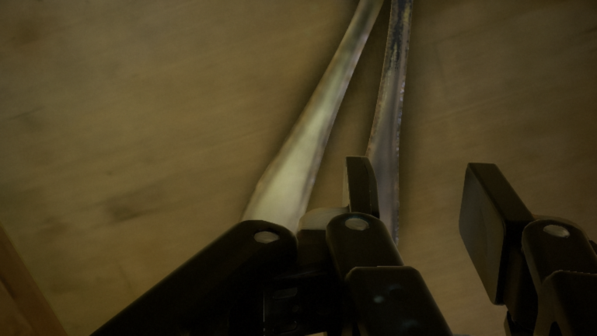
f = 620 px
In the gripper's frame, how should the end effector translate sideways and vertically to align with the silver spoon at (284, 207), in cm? left: 4 centimeters / down: 4 centimeters
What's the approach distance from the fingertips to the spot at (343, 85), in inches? 2 inches
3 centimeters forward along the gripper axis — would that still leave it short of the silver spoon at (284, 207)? yes
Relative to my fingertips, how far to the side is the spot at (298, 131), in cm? left: 3 centimeters
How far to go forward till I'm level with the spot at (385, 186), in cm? 6 centimeters
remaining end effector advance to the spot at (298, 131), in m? 0.06 meters
